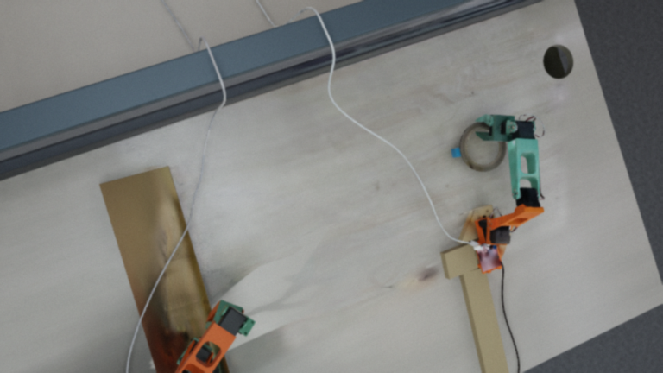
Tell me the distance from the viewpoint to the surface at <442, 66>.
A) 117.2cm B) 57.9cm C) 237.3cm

A) 117.2cm

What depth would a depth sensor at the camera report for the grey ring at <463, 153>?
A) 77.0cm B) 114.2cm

B) 114.2cm

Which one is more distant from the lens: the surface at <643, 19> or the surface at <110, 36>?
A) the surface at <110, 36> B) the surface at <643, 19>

B) the surface at <643, 19>

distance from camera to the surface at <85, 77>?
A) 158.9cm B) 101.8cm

B) 101.8cm

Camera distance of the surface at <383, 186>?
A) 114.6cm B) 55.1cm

A) 114.6cm

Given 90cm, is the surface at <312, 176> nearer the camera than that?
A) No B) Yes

A) No

